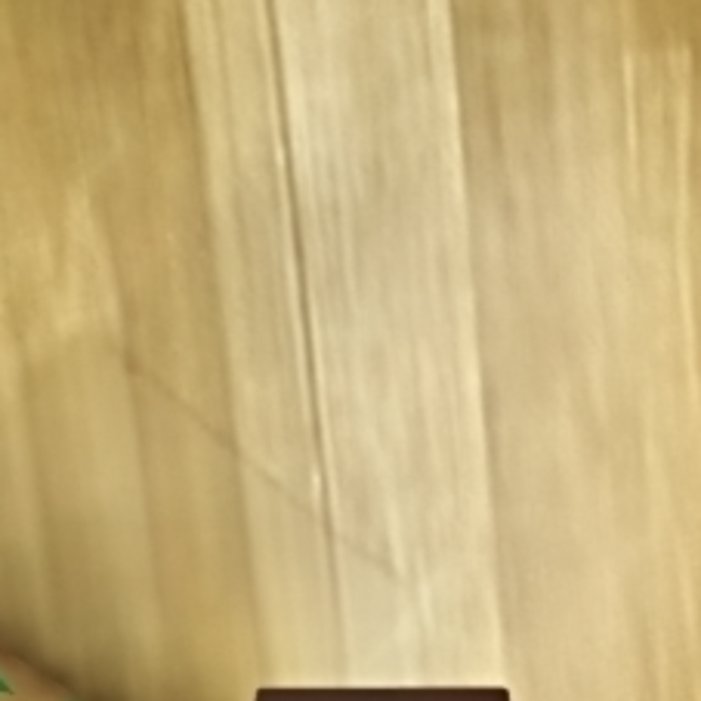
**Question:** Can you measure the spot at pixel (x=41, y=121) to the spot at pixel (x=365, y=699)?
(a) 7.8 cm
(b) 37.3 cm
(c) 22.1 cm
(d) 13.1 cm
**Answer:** d

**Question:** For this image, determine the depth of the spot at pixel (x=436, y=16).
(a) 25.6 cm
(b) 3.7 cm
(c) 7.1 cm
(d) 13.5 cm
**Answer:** a

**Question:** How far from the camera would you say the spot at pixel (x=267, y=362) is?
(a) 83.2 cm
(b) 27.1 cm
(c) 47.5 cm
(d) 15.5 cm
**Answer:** b

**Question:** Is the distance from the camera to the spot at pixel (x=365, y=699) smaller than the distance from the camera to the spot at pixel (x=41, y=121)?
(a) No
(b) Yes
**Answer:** b

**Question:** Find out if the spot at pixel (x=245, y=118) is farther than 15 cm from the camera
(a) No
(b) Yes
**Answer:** b

